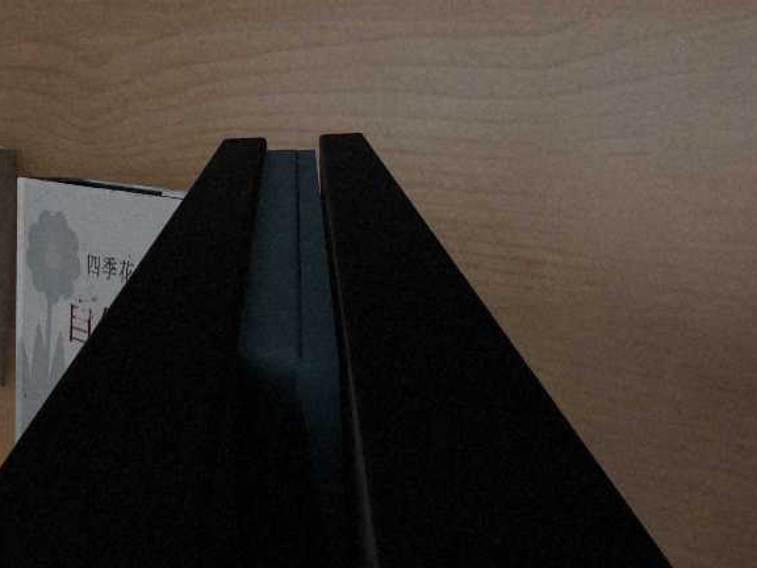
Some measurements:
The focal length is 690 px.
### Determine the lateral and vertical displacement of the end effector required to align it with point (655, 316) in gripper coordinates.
Right 10.2 centimetres, down 6.2 centimetres.

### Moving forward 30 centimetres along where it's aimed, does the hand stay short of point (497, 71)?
No.

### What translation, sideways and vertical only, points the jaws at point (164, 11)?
Left 5.6 centimetres, up 1.0 centimetres.

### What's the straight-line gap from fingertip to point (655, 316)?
16.2 centimetres.

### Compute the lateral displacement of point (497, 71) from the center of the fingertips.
Right 6.3 centimetres.

